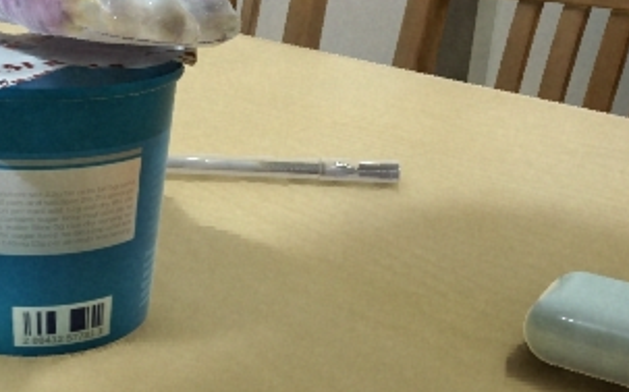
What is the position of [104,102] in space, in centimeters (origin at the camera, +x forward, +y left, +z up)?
(23.8, 5.5, 2.5)

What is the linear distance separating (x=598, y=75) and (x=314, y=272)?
61.0cm

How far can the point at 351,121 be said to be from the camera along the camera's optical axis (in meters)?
0.577

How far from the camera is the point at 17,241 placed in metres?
0.242

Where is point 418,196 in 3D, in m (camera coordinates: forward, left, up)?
(0.440, -0.047, 0.000)

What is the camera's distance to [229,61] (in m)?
0.757

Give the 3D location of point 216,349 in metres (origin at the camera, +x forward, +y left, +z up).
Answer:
(0.274, 0.029, -0.046)

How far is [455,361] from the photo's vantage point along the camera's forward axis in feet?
0.926

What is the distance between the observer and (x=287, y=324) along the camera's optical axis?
29.5cm

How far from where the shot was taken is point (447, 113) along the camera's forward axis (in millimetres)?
618

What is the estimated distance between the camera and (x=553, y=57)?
90.7cm

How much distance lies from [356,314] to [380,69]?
0.476m

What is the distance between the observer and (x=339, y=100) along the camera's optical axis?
63.4 cm

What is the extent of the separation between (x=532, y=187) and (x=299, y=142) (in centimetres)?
12.7

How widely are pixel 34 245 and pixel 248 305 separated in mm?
86

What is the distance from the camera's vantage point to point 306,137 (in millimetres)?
530
